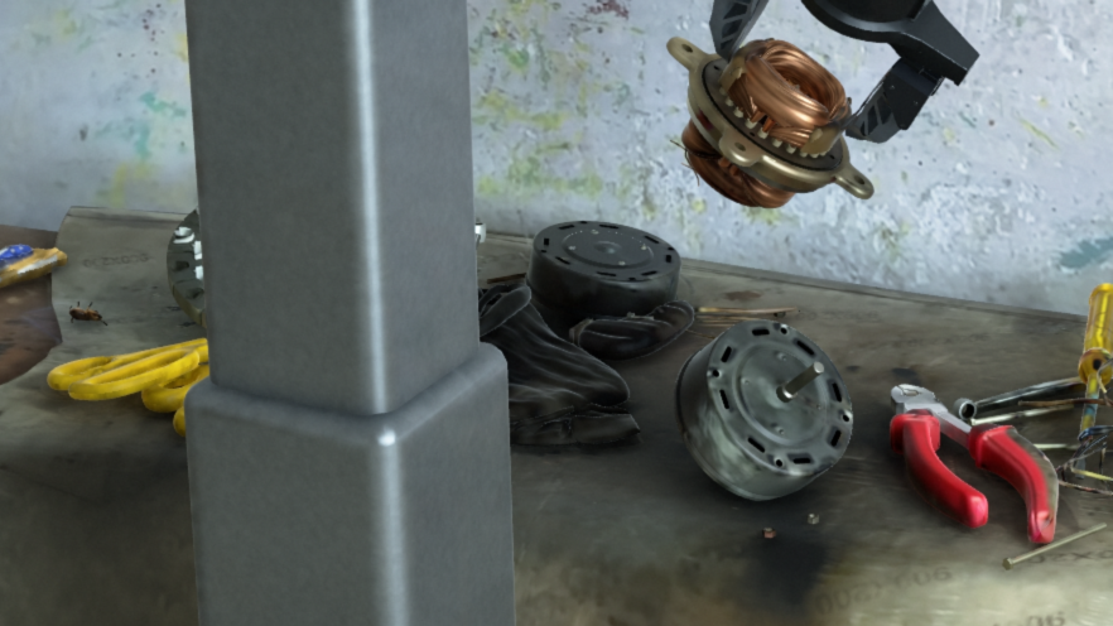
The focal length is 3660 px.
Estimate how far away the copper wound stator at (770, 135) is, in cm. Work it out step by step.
True size ≈ 9.5 cm
Edges: (767, 39), (774, 208)
Size in pixels = √((774 - 767)² + (208 - 39)²) = 169 px
Depth = focal length · true size / size in pixels = 3660 · 9.5 / 169 = 205.7 cm
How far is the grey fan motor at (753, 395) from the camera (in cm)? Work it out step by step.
True size ≈ 9.0 cm
Edges: (714, 340), (812, 480)
Size in pixels = √((812 - 714)² + (480 - 340)²) = 171 px
Depth = focal length · true size / size in pixels = 3660 · 9.0 / 171 = 192.6 cm
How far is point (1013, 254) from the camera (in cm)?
220.5
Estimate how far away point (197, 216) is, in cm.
220.9
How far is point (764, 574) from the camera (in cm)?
189.4
